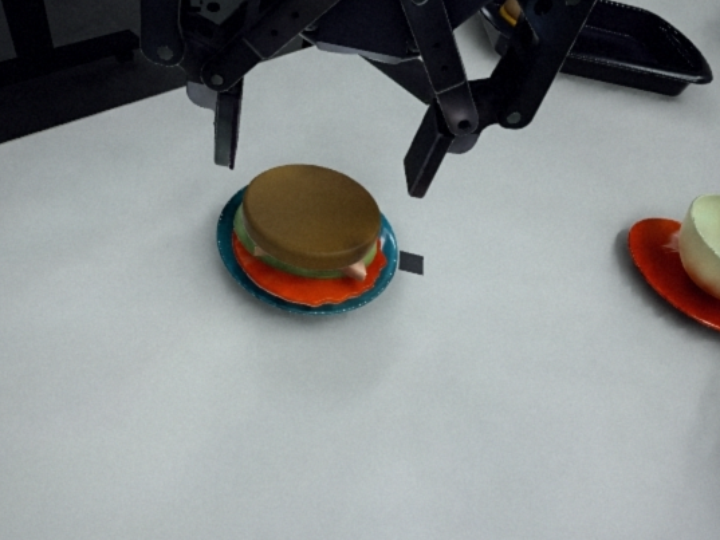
how far away is the toy patty at (335, 225) from the camera in this shot
(Unit: cm) 24.1 cm or so.
Which is farther away in this picture, the surface at (621, 95) or the surface at (503, 279)? The surface at (621, 95).
Give me the range from the camera to the surface at (457, 265). (Unit: cm) It's 30.8 cm away.
